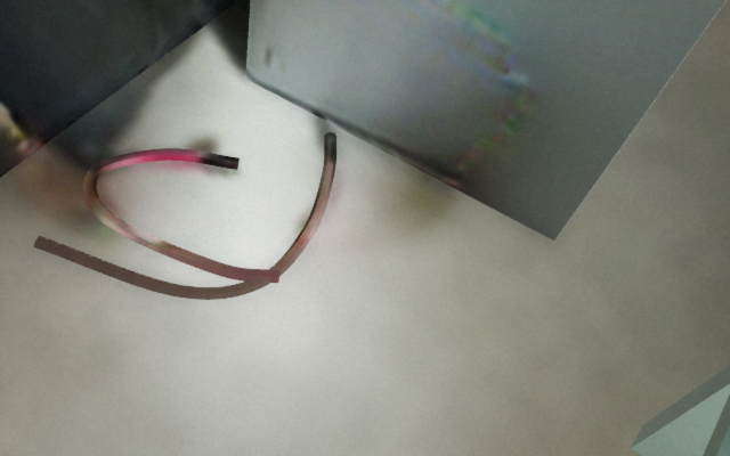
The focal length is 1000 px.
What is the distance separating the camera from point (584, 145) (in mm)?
621

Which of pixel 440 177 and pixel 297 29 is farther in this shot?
pixel 440 177

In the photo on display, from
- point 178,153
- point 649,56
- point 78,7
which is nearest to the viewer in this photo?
point 649,56

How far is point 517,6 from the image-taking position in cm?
55.3

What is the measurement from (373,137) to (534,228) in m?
0.134

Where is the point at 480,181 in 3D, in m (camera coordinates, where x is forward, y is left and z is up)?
(0.706, -0.082, 0.033)

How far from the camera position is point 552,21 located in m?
0.550

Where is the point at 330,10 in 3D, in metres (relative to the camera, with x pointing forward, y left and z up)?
(0.634, 0.022, 0.138)

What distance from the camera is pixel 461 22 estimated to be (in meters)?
0.585

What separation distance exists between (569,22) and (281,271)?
0.257 m

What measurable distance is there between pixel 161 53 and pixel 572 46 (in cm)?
32.5

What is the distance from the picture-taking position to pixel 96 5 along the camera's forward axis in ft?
2.080

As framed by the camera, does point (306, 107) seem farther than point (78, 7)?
Yes

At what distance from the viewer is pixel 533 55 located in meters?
0.578

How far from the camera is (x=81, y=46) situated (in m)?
0.653

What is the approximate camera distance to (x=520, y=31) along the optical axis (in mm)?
568

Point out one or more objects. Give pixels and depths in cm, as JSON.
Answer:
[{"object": "cable", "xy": [249, 288], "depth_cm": 66.7}]
